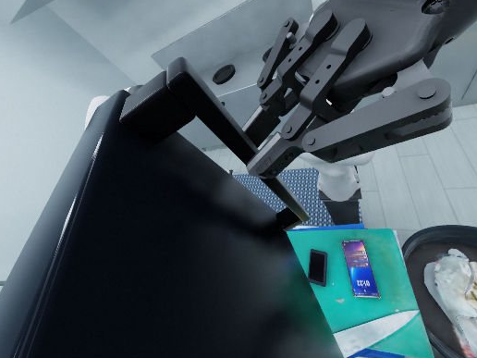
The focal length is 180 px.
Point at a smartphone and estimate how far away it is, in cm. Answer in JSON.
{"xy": [351, 253], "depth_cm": 65.1}
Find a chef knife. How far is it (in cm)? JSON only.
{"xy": [370, 335], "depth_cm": 53.7}
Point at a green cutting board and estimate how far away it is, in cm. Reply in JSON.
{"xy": [385, 264], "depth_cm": 60.6}
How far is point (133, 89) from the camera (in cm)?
66.4
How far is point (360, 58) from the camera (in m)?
0.090
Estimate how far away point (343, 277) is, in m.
0.635
